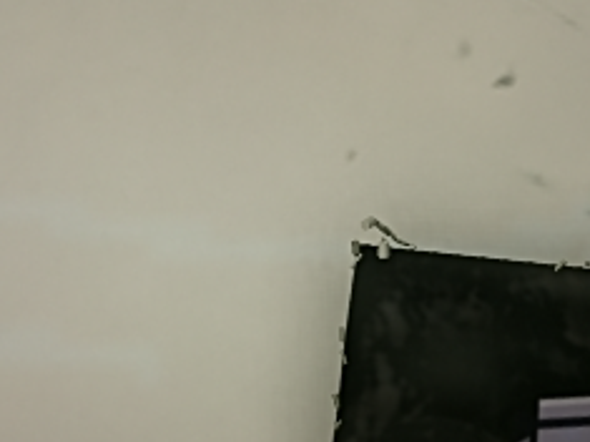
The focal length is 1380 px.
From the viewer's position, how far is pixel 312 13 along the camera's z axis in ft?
0.540

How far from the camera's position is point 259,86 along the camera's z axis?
15.9cm

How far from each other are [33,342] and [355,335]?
0.139ft

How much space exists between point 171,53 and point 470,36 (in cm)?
3.5

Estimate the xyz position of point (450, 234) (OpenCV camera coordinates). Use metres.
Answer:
(0.017, 0.001, 0.148)

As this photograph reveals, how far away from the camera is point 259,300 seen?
14.4 centimetres

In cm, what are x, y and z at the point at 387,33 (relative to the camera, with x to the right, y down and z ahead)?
(1.1, -2.2, 16.3)

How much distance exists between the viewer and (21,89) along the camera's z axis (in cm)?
15.9

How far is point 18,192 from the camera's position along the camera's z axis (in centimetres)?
15.2

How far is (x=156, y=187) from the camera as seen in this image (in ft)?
0.499

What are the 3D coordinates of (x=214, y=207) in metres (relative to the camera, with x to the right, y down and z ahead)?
(-0.009, -0.002, 0.151)

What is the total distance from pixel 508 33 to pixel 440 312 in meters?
0.057

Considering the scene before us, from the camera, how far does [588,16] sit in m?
0.163

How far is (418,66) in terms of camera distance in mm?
160

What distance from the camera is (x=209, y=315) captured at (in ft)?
0.471
